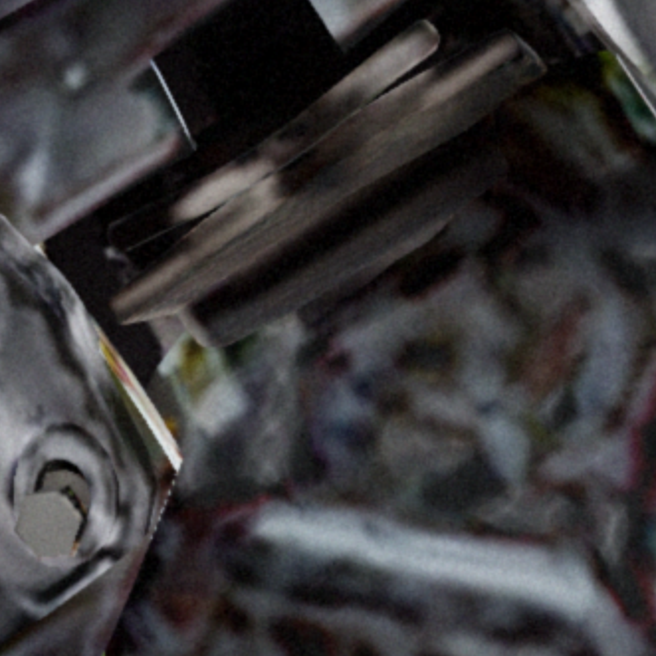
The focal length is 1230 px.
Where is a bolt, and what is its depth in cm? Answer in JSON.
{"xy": [66, 518], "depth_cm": 17.8}
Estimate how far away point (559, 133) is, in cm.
18.8
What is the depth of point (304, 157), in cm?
18.4
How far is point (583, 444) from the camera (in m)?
0.196
